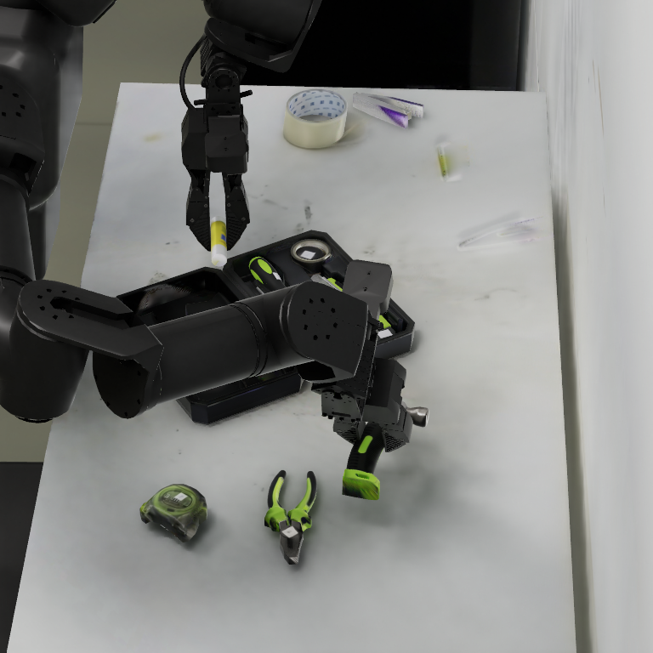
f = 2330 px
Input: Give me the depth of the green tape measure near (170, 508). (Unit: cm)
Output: 259 centimeters
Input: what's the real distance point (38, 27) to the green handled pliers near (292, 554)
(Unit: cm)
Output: 63 centimeters
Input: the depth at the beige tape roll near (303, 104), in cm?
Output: 327 centimeters
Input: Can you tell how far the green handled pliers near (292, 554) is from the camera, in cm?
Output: 255 centimeters
